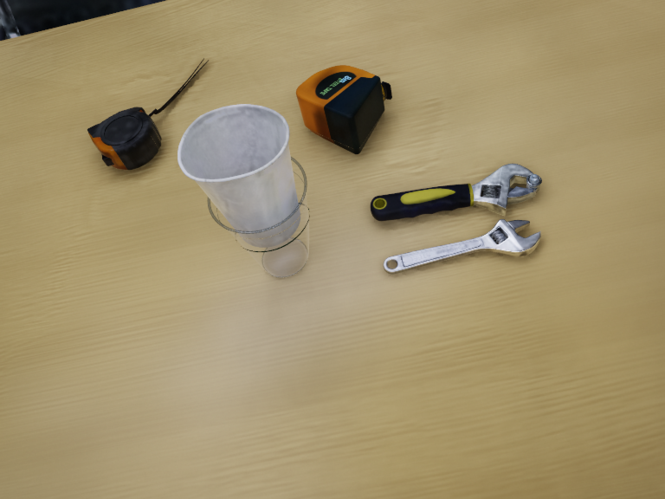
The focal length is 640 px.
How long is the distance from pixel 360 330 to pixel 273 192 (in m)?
0.160

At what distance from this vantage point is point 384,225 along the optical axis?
64.9 centimetres

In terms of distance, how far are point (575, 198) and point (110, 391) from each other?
0.483 meters

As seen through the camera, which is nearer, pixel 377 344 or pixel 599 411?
pixel 599 411

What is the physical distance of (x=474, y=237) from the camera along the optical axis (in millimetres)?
624

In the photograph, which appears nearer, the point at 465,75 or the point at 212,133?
the point at 212,133

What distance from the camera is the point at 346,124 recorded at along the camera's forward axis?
670 millimetres

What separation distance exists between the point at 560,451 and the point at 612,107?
0.377 meters

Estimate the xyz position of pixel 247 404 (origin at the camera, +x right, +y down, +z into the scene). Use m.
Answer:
(-0.076, 0.137, 0.570)

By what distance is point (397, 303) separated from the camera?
1.966 ft

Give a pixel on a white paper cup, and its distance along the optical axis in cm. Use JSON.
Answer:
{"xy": [240, 144], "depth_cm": 55.8}

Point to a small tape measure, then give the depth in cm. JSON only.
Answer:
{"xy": [125, 148], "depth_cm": 72.3}

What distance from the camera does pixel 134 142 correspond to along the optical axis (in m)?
0.725

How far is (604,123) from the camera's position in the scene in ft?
2.209

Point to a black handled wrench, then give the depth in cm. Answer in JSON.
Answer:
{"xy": [390, 204], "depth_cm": 63.9}

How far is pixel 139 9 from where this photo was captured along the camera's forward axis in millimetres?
926

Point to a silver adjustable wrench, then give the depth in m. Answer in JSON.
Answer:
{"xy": [505, 237], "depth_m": 0.610}

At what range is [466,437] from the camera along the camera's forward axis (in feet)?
1.715

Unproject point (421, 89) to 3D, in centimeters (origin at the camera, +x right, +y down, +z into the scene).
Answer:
(10.3, -18.6, 74.5)

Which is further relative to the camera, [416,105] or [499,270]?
[416,105]

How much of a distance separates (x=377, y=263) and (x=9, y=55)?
2.139ft
